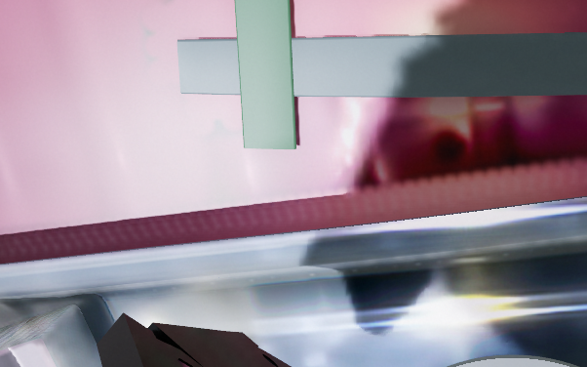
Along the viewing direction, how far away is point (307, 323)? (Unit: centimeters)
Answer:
23.9 cm
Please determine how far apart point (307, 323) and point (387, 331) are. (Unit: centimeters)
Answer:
2.5 cm
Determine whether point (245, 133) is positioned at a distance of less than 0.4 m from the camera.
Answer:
yep
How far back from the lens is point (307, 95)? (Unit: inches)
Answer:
8.5 in
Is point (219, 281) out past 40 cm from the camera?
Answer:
nope
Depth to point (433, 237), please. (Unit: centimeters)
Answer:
20.3 cm
